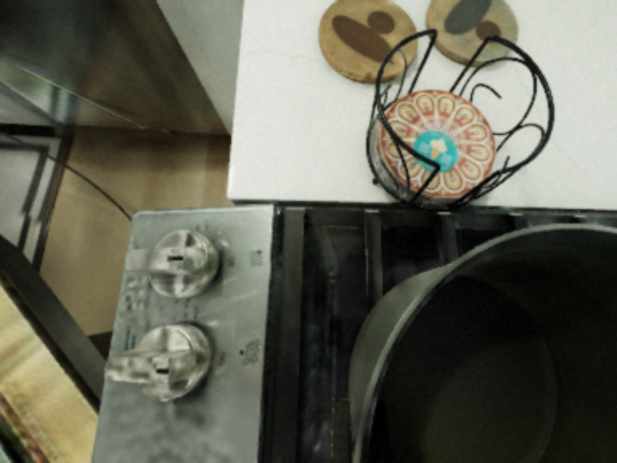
Do you think the black wire basket at (537,151) or the black stove grate at (442,224) is closer to the camera? Tell me briefly.
The black wire basket is closer to the camera.
So how far away from us is the spot at (588,388) in this picture? Tell me briefly.
About 15.1cm.
For my depth test, please say which of the spot at (584,296) and the range knob at (187,365) is the farther object. Tell me briefly.
Probably the range knob at (187,365).
What distance separates the spot at (444,87) from the black wire basket at (537,151)? Tell me briefly.
Approximately 14.1cm.
Quick one: the spot at (444,87) or the spot at (195,201), which is farther out from the camera? Tell me briefly.
The spot at (195,201), by depth.
